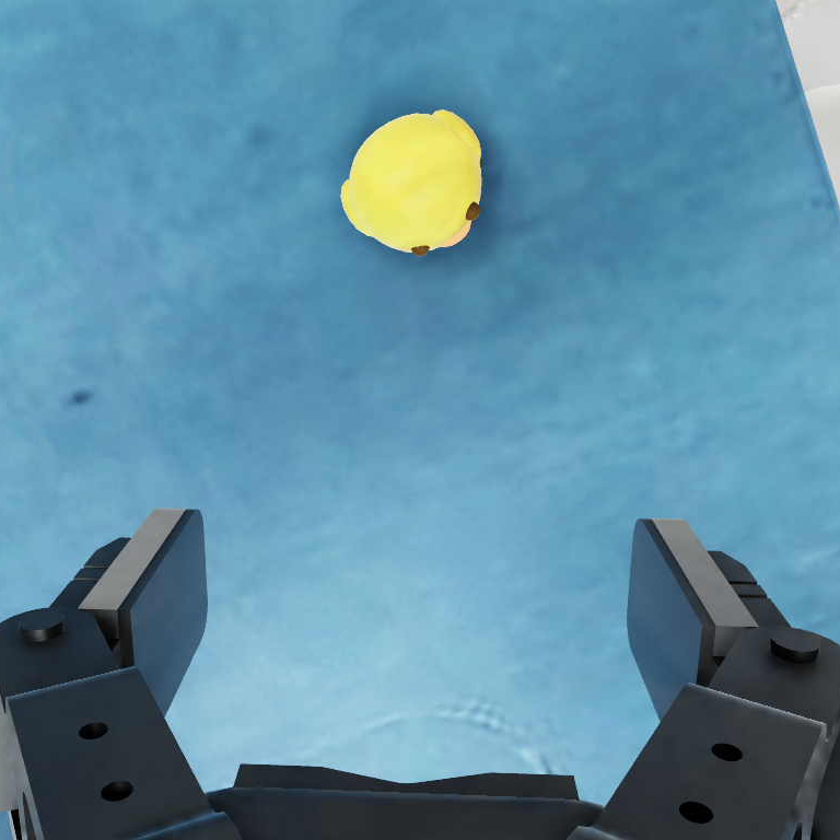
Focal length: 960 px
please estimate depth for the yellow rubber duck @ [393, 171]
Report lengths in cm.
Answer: 22.1 cm
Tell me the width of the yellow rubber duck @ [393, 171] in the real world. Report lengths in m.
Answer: 0.032 m
